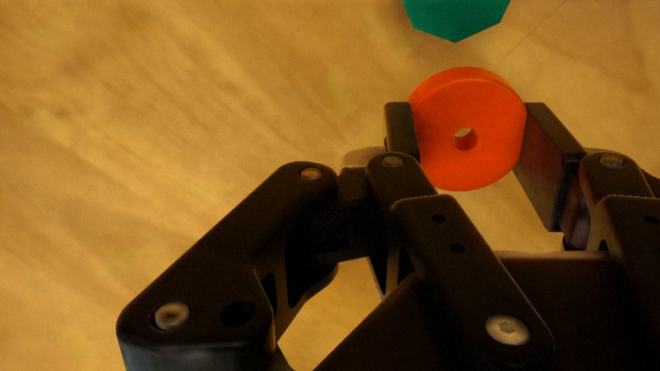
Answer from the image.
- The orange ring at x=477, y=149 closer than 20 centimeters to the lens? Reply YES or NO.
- YES.
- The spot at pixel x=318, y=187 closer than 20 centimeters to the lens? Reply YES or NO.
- YES.
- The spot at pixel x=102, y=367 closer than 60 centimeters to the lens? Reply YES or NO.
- YES.
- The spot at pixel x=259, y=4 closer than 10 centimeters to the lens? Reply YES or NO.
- NO.
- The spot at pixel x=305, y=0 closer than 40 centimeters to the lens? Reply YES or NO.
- YES.
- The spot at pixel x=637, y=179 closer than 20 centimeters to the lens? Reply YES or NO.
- YES.
